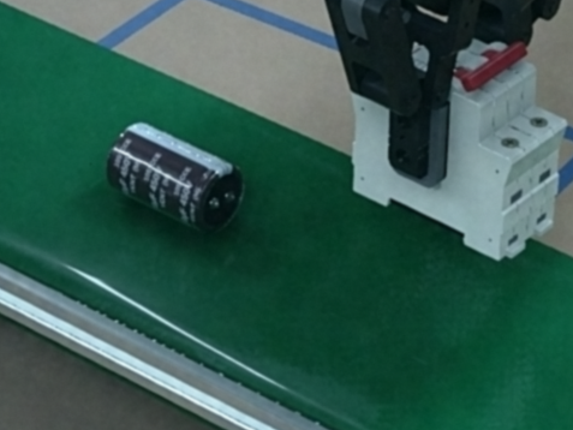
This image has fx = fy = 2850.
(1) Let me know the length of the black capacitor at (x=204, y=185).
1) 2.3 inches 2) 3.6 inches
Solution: 1) 2.3 inches
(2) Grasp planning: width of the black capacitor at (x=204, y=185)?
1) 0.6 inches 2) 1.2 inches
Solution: 2) 1.2 inches
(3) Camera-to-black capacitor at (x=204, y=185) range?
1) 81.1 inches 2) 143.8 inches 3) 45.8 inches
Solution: 3) 45.8 inches
